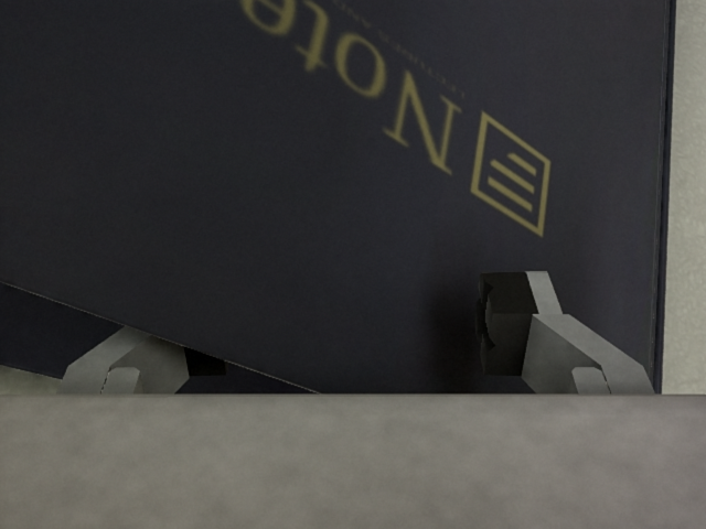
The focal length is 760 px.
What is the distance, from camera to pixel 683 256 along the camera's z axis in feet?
1.068

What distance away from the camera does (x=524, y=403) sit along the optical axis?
4.87 inches

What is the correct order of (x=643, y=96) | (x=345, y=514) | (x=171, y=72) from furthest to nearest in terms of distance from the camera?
1. (x=643, y=96)
2. (x=171, y=72)
3. (x=345, y=514)

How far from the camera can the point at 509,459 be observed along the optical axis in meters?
0.114

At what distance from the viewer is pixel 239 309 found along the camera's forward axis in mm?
154

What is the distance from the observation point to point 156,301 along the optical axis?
0.467ft

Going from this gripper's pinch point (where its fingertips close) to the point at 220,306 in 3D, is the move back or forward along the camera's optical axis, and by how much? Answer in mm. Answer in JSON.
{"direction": "back", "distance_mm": 25}

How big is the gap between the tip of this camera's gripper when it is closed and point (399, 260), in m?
0.016

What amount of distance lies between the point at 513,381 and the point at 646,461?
0.095 meters

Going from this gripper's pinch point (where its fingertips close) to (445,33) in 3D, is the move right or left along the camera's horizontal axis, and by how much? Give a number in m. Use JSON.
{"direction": "right", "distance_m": 0.025}

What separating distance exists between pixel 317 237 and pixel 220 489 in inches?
2.86

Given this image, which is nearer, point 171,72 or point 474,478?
point 474,478

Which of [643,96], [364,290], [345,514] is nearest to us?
[345,514]

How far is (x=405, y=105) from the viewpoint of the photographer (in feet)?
0.642

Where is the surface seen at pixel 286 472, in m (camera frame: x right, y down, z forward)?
(-0.010, 0.031, 0.112)

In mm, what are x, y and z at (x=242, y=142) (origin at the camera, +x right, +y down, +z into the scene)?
(-23, -26, 161)

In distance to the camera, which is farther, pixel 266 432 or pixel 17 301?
pixel 17 301

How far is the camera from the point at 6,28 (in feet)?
0.431

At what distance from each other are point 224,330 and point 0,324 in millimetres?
116

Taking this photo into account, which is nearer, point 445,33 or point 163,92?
point 163,92

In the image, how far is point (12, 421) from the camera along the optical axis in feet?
0.393

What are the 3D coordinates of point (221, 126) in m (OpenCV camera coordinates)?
(-0.027, -0.029, 0.158)

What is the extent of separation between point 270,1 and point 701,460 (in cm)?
12.7

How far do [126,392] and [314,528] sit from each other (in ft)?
0.160

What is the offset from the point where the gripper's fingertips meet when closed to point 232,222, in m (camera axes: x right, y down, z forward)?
(-0.025, -0.015, -0.020)

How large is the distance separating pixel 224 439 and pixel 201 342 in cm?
3.4

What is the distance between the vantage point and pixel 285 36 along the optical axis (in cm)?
17.3
